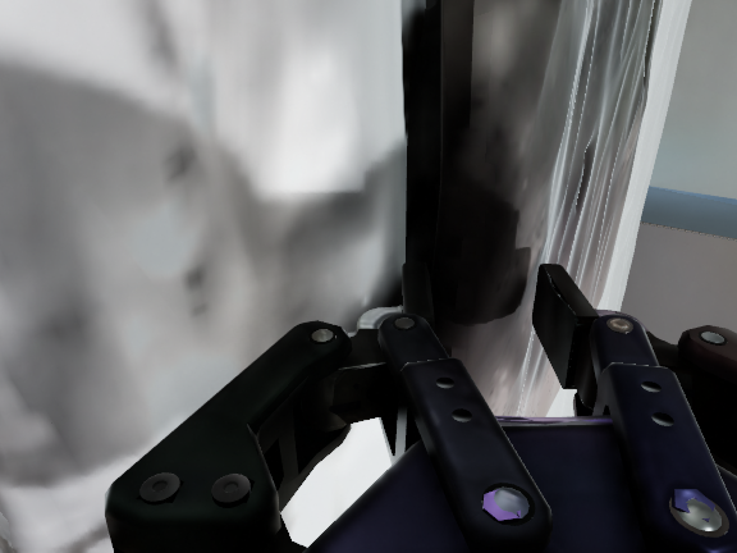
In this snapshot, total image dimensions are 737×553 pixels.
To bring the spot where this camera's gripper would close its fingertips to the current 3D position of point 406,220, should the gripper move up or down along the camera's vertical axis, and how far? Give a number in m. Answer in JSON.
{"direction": "up", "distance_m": 0.020}

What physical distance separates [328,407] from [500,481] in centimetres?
5.3

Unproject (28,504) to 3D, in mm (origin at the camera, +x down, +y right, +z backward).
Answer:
(46, -68, -109)

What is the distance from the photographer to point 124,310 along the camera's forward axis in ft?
0.346

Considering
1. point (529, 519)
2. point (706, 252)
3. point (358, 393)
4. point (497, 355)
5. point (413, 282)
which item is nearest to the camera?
point (529, 519)

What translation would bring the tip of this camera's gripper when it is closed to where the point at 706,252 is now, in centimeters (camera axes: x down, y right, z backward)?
(-7.3, 96.3, -133.4)

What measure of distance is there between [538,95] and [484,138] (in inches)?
0.81

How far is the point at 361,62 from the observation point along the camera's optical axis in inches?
4.56

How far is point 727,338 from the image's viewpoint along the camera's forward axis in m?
0.112

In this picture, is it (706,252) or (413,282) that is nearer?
(413,282)

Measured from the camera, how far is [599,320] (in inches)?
4.74

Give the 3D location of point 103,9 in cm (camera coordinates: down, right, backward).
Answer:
(-4.0, -4.0, -8.1)

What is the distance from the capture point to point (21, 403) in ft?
0.319

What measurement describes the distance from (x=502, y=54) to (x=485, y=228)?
44 mm

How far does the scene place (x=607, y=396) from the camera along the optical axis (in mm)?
96

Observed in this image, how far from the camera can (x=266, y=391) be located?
9.8cm

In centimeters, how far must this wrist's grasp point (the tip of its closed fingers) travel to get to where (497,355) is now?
2.6

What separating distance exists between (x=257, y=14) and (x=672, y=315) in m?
1.847

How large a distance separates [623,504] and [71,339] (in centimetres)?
9.7

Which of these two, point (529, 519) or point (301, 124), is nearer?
point (529, 519)

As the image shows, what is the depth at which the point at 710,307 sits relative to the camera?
156.3cm

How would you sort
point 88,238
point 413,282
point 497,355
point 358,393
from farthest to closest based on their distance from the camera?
point 497,355, point 413,282, point 358,393, point 88,238

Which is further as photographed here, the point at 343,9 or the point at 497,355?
the point at 497,355

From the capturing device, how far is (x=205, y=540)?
0.073 metres

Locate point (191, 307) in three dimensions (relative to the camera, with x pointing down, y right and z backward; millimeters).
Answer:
(7, -38, -116)

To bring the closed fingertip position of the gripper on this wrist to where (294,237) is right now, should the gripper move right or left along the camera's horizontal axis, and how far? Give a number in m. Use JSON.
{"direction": "left", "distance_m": 0.053}

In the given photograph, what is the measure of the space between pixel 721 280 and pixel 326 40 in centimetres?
176.2
